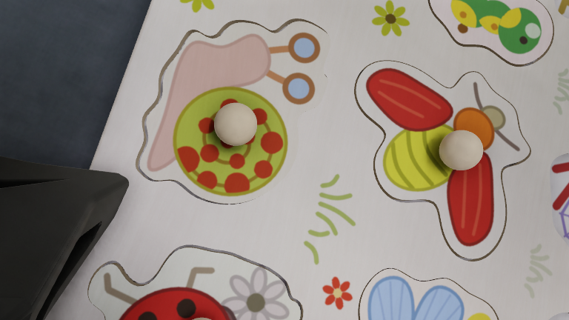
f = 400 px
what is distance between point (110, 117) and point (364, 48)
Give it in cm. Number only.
8.5
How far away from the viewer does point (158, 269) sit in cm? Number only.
11.5
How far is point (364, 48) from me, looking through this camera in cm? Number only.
13.3
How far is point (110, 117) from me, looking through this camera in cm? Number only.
12.0
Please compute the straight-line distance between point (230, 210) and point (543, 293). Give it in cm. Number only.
10.4
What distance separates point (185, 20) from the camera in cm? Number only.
12.7
